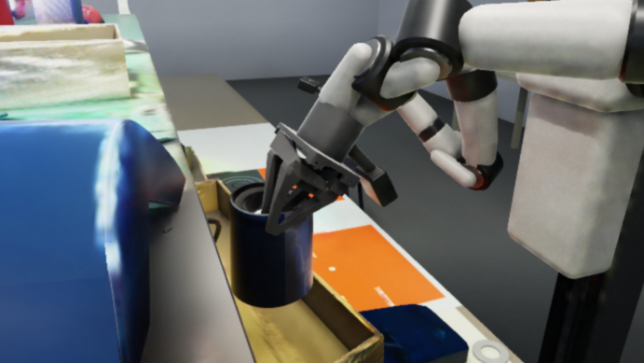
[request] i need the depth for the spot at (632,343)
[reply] About 191.6 cm
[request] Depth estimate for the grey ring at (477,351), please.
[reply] About 79.8 cm
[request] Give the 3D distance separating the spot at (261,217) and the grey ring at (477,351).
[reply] About 49.6 cm
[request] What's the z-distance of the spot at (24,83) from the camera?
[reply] About 55.1 cm
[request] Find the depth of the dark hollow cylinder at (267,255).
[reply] About 52.2 cm
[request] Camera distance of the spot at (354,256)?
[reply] About 107.3 cm
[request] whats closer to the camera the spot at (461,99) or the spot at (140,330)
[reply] The spot at (140,330)
